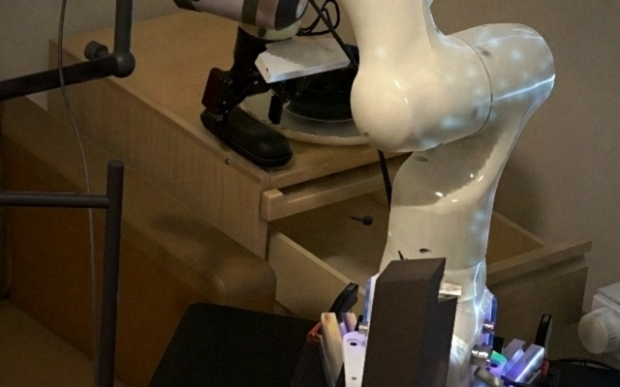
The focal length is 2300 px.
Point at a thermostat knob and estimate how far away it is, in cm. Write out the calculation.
Pixel: (596, 337)
Edge pixels: (599, 308), (599, 353)
Size in the image = 353 − 308 = 45 px
Real size ≈ 6.2 cm
Distance = focal length × real size / size in the image = 2300 × 6.2 / 45 = 316.9 cm
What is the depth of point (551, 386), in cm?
270.1
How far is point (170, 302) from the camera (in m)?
3.070
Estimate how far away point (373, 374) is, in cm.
234.1
